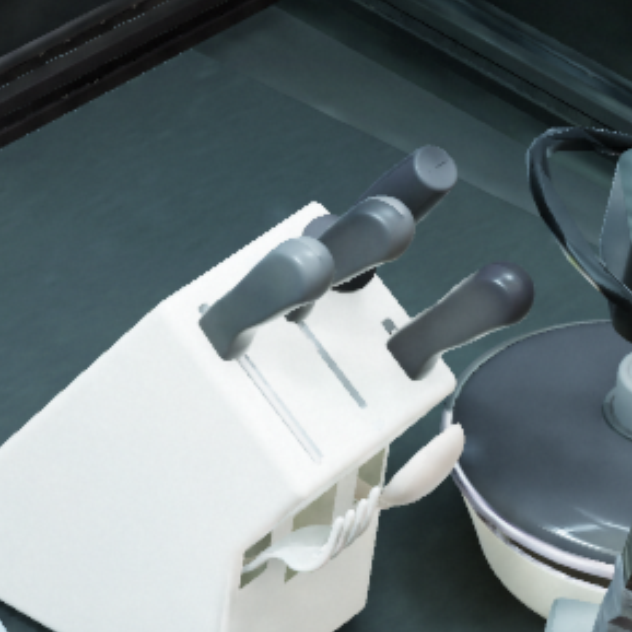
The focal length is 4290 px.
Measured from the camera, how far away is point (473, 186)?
1454 mm

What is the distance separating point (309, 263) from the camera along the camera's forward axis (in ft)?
3.661

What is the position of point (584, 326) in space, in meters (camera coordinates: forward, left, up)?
(1.310, -0.082, -0.003)

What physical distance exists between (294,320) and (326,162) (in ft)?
0.956

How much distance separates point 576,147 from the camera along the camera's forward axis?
101.2 centimetres

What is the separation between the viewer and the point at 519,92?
149.3 centimetres

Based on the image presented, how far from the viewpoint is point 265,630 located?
121.5 cm

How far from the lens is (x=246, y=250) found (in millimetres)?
1178

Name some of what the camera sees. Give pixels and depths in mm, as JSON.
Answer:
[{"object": "toy kitchen knife", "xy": [390, 224], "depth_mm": 1137}, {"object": "toy fork", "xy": [316, 545], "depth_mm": 1175}]

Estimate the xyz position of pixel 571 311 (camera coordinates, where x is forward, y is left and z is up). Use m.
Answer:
(1.402, -0.083, 0.001)

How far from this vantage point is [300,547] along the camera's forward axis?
1.175 m

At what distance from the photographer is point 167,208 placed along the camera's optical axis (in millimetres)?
1427
